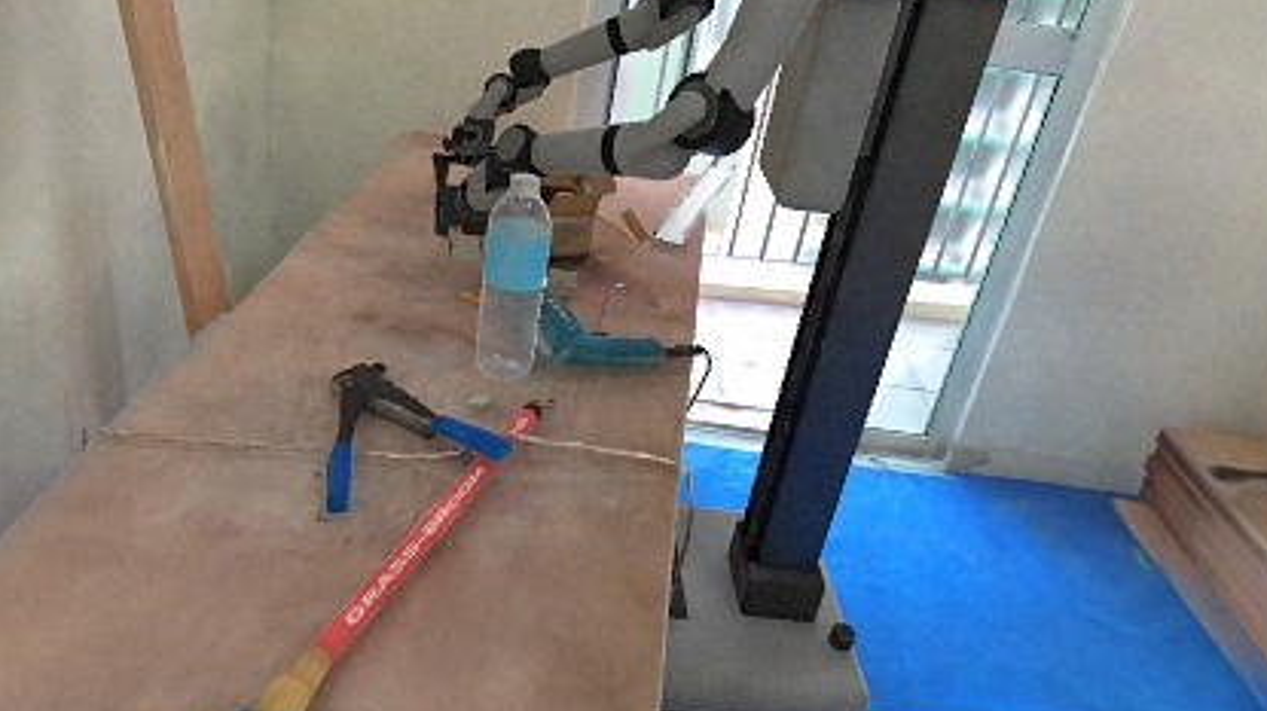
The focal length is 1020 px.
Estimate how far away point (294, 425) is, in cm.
114.1
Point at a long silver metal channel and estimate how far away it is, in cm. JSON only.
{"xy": [676, 218], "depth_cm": 182.4}
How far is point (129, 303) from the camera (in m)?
1.61
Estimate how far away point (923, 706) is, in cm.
184.9
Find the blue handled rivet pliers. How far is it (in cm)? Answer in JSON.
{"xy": [416, 416], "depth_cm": 114.1}
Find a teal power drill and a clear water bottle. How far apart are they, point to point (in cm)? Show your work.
Teal power drill: pixel (624, 352), depth ≈ 130.9 cm
Clear water bottle: pixel (520, 306), depth ≈ 122.1 cm
Offset across the image ≈ 14.3 cm
Depth offset = 130.9 - 122.1 = 8.8 cm
Total distance = √(offset across the image² + depth offset²) = √(14.3² + 8.8²) = 16.8 cm
